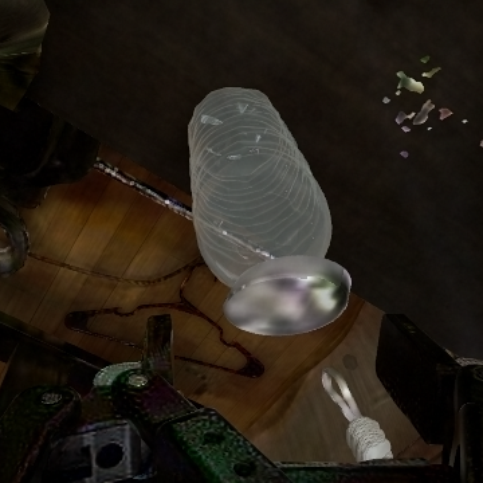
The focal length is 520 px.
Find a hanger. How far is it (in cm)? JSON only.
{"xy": [75, 317], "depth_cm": 99.2}
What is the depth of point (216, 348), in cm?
104.1
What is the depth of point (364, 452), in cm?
23.3
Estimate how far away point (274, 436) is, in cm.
103.6
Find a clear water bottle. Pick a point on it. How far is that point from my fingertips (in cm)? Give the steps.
Where the fingertips would meet: pixel (271, 330), depth ≈ 16.8 cm
Clear water bottle: pixel (269, 184), depth ≈ 20.3 cm
Forward = object depth − fingertip depth = 20.3 − 16.8 = 3.5 cm
Right of the fingertips ≈ 0.5 cm
Down from the fingertips ≈ -5.1 cm
Total distance = √(forward² + right² + down²) = √(3.5² + 0.5² + (-5.1)²) = 6.2 cm
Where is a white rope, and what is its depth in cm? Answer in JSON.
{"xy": [361, 434], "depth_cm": 24.0}
